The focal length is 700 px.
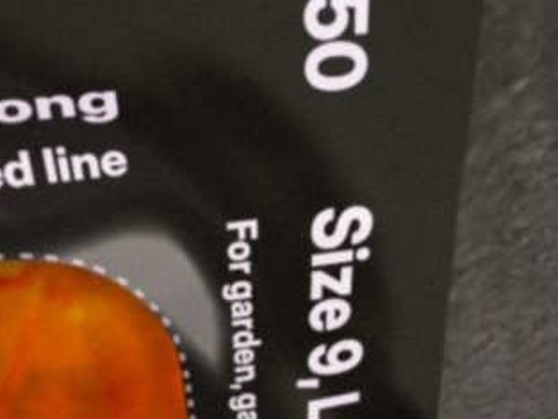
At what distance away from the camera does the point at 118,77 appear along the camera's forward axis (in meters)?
0.077

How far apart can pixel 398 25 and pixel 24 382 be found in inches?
2.79

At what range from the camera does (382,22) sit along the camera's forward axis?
0.260ft

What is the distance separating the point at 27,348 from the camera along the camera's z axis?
99mm

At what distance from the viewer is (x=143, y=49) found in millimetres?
76

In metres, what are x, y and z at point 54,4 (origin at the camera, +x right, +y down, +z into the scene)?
(-0.023, -0.022, 0.072)

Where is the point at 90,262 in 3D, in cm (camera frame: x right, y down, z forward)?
(-2.4, 0.6, 8.9)

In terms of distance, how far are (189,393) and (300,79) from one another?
0.162 feet

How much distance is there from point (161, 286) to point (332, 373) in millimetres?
31

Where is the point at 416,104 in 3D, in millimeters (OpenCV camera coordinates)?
(17, -13, 86)

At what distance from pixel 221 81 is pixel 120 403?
56mm

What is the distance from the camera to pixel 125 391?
10.9 cm

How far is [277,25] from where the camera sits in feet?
0.254

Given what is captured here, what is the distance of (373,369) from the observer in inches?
4.27

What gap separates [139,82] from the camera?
0.256ft

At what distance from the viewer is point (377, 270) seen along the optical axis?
9.9 cm

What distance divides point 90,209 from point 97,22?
0.023m
